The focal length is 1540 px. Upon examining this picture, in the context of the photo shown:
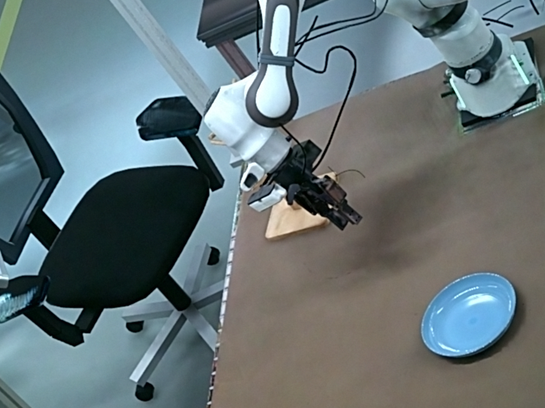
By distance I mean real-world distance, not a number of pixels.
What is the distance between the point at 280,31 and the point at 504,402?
792 millimetres

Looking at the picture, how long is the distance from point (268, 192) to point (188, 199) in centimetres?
135.7

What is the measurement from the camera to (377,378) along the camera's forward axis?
9.795 feet

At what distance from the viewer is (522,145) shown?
126.88 inches

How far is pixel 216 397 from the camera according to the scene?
126.02 inches

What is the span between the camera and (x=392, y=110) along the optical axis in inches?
139.63

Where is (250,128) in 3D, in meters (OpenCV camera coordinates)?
(-0.042, -0.145, 2.971)

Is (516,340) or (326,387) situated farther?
(326,387)

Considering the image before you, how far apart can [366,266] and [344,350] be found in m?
0.218

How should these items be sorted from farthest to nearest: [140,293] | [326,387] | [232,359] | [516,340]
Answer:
[140,293] > [232,359] > [326,387] > [516,340]

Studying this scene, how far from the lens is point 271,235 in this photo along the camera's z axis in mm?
3452

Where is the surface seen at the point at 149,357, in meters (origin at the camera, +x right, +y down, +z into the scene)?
(-0.362, 0.454, 4.536)

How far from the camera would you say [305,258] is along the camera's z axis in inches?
132.00

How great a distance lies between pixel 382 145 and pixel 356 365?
2.078ft

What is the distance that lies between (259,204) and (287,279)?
14.54 inches

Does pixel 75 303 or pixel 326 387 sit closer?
pixel 326 387

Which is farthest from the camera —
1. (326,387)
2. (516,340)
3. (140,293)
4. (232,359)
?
(140,293)

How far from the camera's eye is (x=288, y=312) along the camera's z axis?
3.261 meters

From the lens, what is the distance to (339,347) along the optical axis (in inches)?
122.18

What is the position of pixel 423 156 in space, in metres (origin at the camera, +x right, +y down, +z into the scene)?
(0.329, -0.104, 3.373)

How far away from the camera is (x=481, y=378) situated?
2.844 metres

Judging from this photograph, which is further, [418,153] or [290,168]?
[418,153]

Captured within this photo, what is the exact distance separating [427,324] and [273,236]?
0.570 metres
